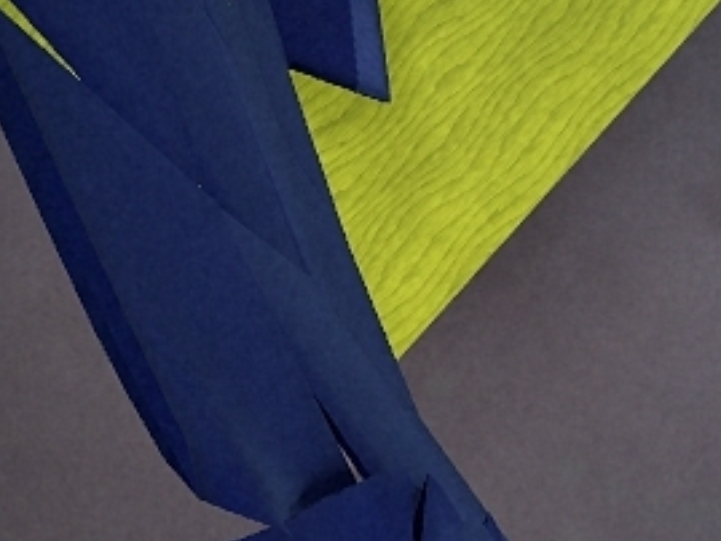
### What depth would a depth sensor at the camera report for point (440,210)? Give it in m.
0.645 metres

### Along the viewing direction, how far away is point (540,108)? Give it in m.
0.642 metres

### Camera distance of point (25,135)? Give it in m.
0.201 metres

